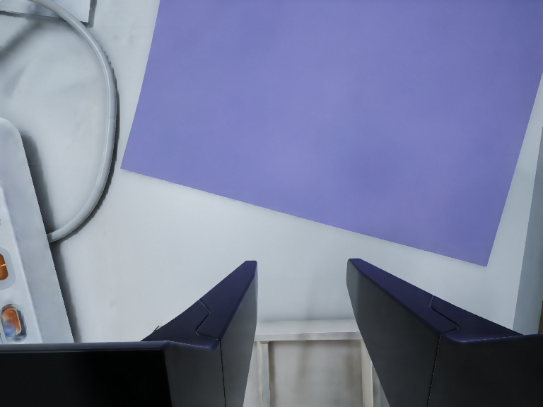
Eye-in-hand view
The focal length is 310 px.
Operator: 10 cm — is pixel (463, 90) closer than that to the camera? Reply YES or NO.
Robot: NO
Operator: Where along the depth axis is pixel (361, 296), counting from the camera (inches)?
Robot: About 3.7 in.
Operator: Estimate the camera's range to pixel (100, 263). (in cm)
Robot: Roughly 26.4 cm from the viewpoint.
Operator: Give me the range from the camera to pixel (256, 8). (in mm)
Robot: 261 mm or so.
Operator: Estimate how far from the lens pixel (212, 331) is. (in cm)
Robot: Its depth is about 6.1 cm.
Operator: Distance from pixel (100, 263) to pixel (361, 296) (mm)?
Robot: They're about 245 mm apart.
